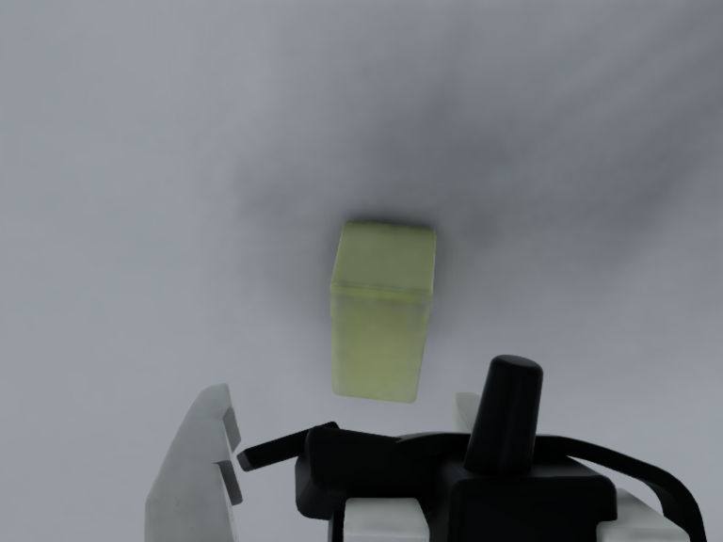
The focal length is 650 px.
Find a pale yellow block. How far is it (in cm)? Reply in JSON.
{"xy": [388, 273], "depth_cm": 12.8}
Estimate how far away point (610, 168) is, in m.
0.121
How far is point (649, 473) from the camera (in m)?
0.050
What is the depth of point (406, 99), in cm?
11.6
